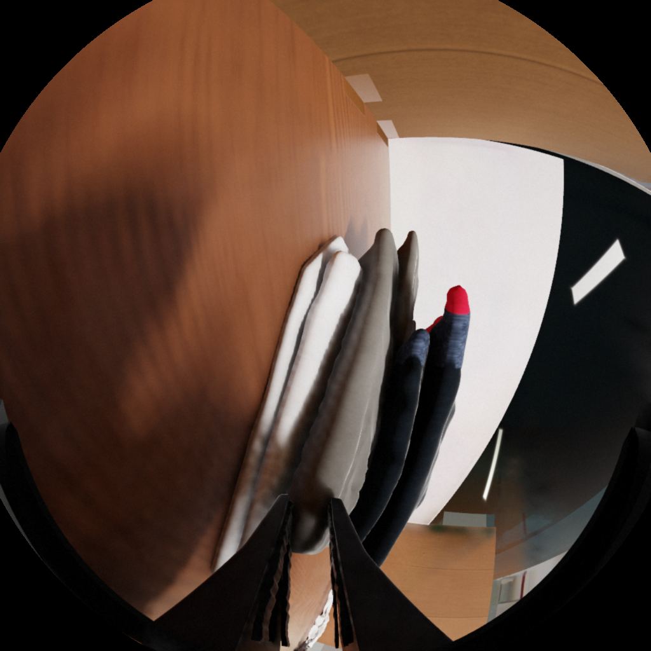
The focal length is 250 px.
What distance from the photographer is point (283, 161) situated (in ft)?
0.326

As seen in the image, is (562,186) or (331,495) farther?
(562,186)

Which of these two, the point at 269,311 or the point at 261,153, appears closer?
the point at 261,153

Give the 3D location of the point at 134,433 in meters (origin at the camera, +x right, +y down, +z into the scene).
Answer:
(-0.051, 0.029, 0.050)

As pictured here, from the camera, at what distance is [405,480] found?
0.146m

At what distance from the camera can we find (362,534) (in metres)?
0.131

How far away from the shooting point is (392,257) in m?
0.172

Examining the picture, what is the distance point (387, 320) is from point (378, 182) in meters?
0.254

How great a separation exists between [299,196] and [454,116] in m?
0.299

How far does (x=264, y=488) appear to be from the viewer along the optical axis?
9.2 cm

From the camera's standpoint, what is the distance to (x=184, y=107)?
0.150 feet

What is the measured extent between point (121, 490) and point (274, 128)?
0.143 metres

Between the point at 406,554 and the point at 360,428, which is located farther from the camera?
the point at 406,554

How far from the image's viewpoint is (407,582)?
28.77 inches

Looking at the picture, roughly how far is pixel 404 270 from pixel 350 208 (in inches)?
2.90

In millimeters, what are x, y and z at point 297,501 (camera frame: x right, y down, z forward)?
(-11, 69, 82)

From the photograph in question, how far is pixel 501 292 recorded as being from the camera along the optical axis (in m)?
0.435
